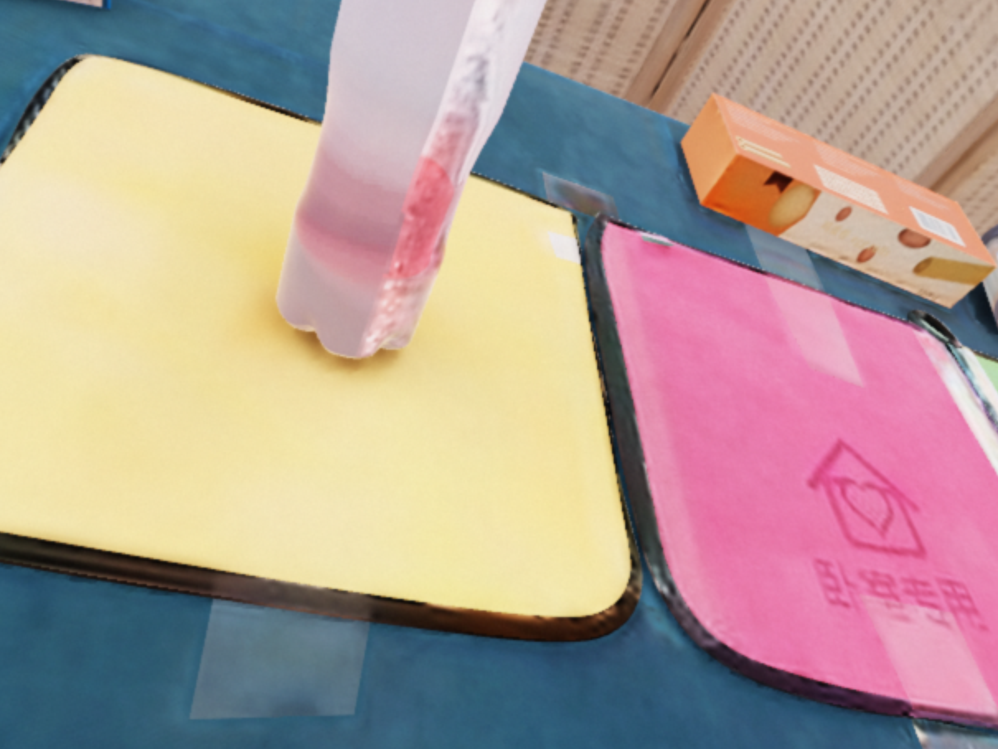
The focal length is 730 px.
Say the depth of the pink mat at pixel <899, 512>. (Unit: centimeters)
39.5

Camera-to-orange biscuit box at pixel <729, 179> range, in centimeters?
51.9

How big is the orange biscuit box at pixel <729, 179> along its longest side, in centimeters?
25.2

